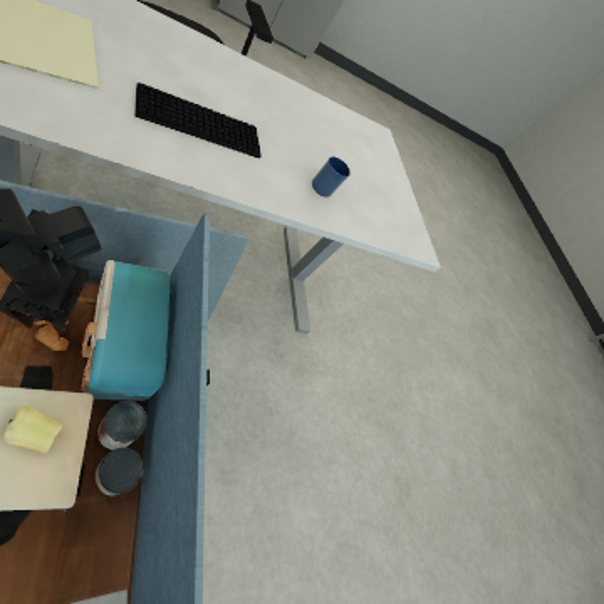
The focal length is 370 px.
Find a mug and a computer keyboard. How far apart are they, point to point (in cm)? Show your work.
Mug: at (324, 182), depth ≈ 110.2 cm
Computer keyboard: at (171, 116), depth ≈ 97.0 cm
Offset in the image plane ≈ 44.6 cm
Depth offset = 110.2 - 97.0 = 13.2 cm
Straight-line distance = √(offset in the image plane² + depth offset²) = √(44.6² + 13.2²) = 46.5 cm
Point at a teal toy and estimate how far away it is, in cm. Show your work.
Location: (135, 326)
Edge pixels: (122, 398), (129, 263)
Size in pixels = √((129 - 122)² + (398 - 263)²) = 135 px
Real size ≈ 22.2 cm
Depth = focal length · real size / size in pixels = 370 · 22.2 / 135 = 60.8 cm
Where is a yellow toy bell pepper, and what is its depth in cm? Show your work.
Location: (42, 428)
Edge pixels: (10, 420), (52, 442)
Size in pixels = √((52 - 10)² + (442 - 420)²) = 47 px
Real size ≈ 5.7 cm
Depth = focal length · real size / size in pixels = 370 · 5.7 / 47 = 44.9 cm
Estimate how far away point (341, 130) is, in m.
1.424
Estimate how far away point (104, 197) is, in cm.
165.8
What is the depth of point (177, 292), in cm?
64.0
